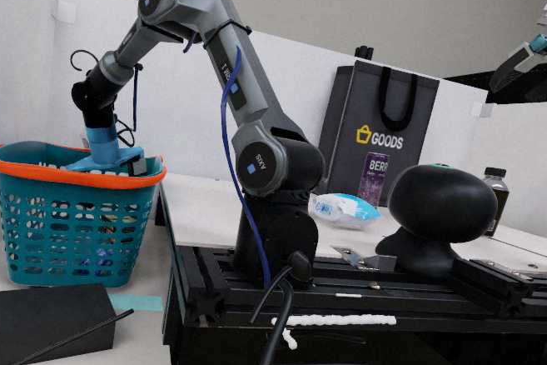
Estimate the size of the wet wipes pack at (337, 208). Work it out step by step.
Physical span ≈ 13.7 cm
Edges: (312, 206), (380, 213)
Span in the image = √((380 − 312)² + (213 − 206)²) = 68 px
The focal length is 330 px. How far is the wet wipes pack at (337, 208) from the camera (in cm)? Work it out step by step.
Distance from the camera = focal length × physical span ÷ span in the image = 330 × 13.7 ÷ 68 = 66.5 cm
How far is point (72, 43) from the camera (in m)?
0.87
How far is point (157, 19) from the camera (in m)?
0.44
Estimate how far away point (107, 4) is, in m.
0.87
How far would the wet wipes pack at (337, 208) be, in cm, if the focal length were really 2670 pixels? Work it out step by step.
Distance from the camera = focal length × physical span ÷ span in the image = 2670 × 13.7 ÷ 68 = 537.9 cm
